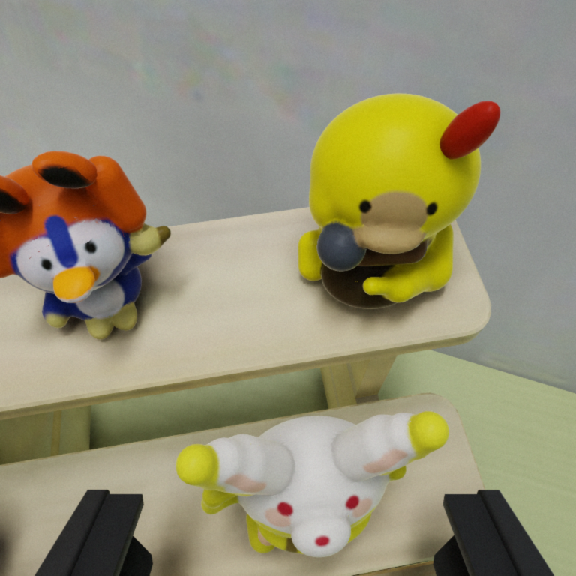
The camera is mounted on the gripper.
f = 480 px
Question: is pixel column 332, row 137 nearer to camera compared to pixel column 137, row 416
(yes/no)
Answer: yes

Question: Pixel column 8, row 403 farther than the yellow figurine at column 391, row 152 by in mm? Digits only.
Answer: 26

Question: Estimate the distance that separates the yellow figurine at column 391, row 152 and pixel column 8, row 403. In mm, please. Digits only.
Answer: 111

